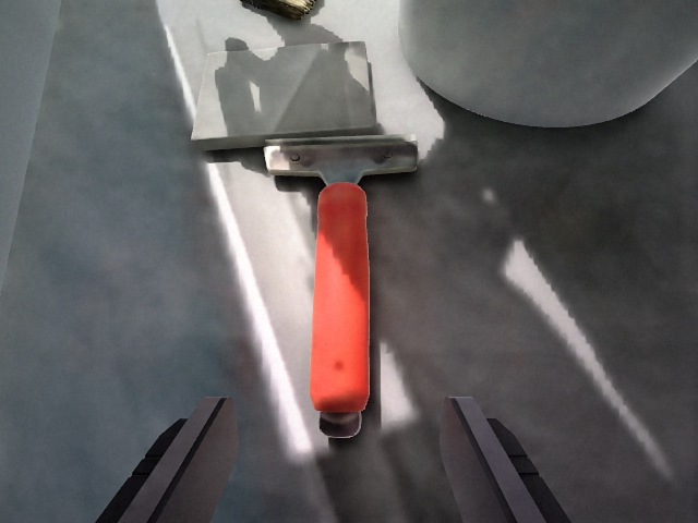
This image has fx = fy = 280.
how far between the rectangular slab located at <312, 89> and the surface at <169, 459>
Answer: Around 8.8 inches, point to point.
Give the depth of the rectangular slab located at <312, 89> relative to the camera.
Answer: Somewhere near 8.2 inches.
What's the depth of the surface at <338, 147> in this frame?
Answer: About 7.5 inches.
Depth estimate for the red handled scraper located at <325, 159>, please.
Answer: Roughly 7.4 inches.
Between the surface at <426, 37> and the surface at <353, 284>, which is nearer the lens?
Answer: That would be the surface at <353, 284>.
